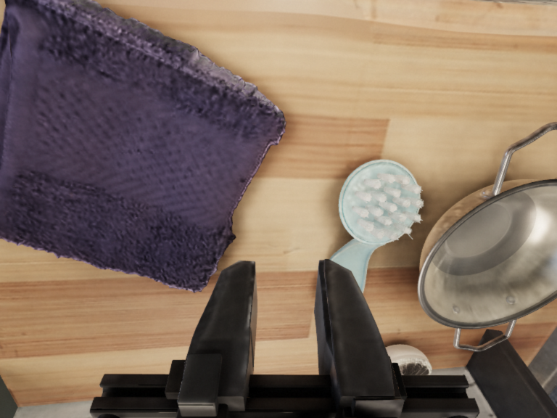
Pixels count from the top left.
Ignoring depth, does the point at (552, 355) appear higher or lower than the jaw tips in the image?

lower

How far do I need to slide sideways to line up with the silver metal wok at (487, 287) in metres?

right 0.125 meters

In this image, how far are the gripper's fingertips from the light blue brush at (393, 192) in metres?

0.066 meters

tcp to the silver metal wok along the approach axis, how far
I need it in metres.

0.059 meters

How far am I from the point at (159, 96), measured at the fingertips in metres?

0.084 meters

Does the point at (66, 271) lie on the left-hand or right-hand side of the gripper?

left

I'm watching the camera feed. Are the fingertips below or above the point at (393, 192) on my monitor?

below

